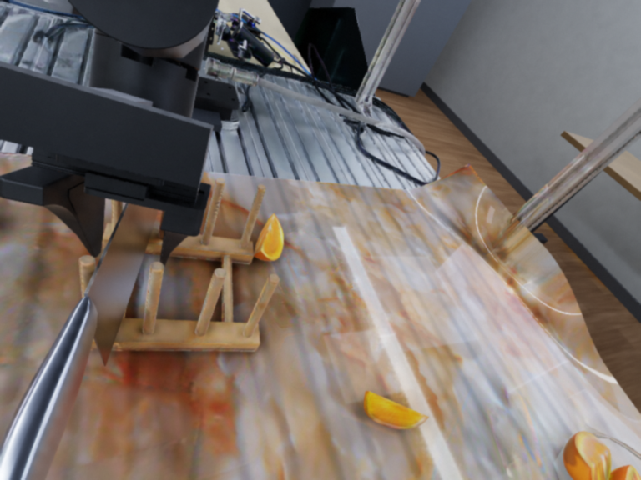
Question: Quick check: how far is the orange wedge at pixel 378,406 from the wooden rack at pixel 149,338? [cm] Just the number.
Answer: 22.2

Question: what is distance of the wooden rack at pixel 149,338 to the camera
[cm] Just the number.
Answer: 31.2

Question: Which is nearer to us in this shot, the kitchen knife at pixel 108,290 or the orange wedge at pixel 378,406?
Answer: kitchen knife

Question: At what distance from the camera does the point at 152,365 appear? [cm] Just the number.
Answer: 31.4

Question: the depth at the point at 27,298? [cm] Just the number.
Answer: 31.2

Question: Which is nearer to the camera, would you say: the point at 172,5 or the point at 85,279?
Answer: point at 172,5

Question: Relative to the camera, is the point at 95,68 farther off than the point at 110,277? True or false?
Answer: false

Question: What's the z-distance of the point at 193,260 from the camera? [cm] Just the number.
Answer: 40.5

